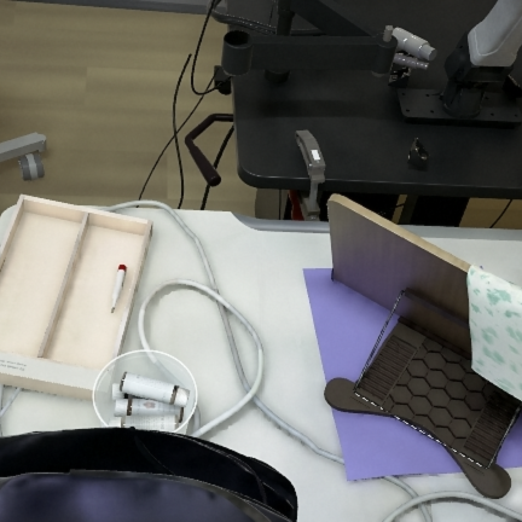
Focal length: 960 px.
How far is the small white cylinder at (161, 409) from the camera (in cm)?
109.5
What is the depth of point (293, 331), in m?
1.254
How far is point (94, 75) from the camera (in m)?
2.642
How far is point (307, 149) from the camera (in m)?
1.390
